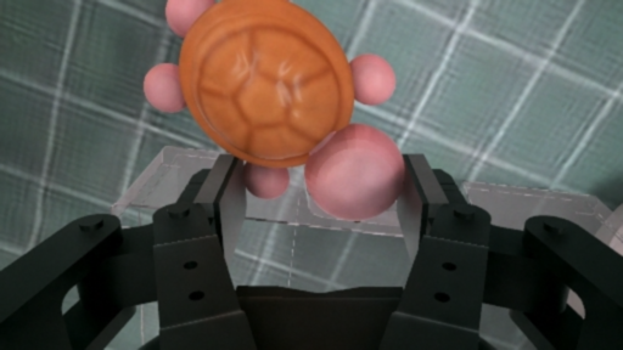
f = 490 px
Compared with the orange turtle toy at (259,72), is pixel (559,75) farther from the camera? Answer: yep
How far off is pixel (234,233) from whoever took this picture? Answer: 14.1 cm
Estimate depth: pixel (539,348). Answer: 10.5 cm
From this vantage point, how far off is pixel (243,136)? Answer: 13.4 cm
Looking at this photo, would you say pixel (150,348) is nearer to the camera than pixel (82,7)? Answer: yep
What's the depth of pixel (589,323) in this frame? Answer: 9.0 cm
